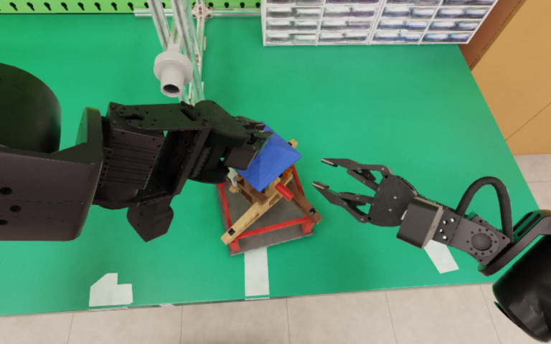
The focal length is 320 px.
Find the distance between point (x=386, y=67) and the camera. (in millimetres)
958 mm.
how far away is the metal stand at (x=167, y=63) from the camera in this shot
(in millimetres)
560 mm.
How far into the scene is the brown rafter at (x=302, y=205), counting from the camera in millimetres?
603 mm.
